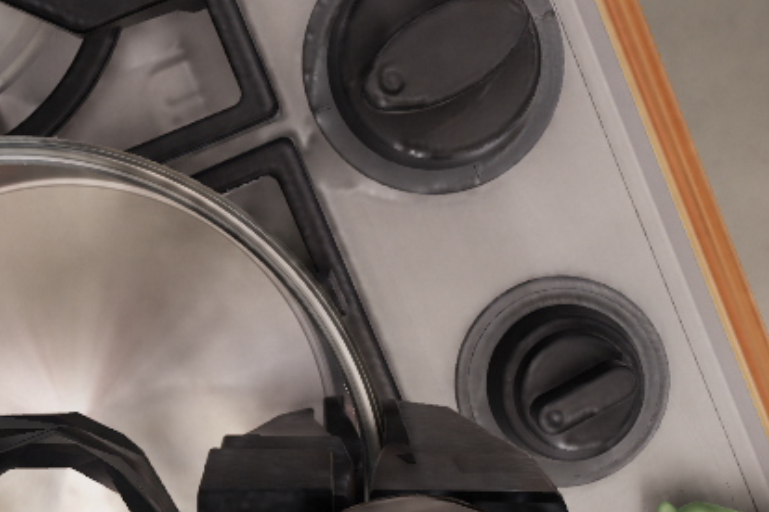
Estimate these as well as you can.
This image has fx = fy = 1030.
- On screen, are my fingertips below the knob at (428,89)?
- Yes
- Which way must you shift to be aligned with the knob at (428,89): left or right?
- Right
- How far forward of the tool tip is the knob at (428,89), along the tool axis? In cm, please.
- 6.8 cm
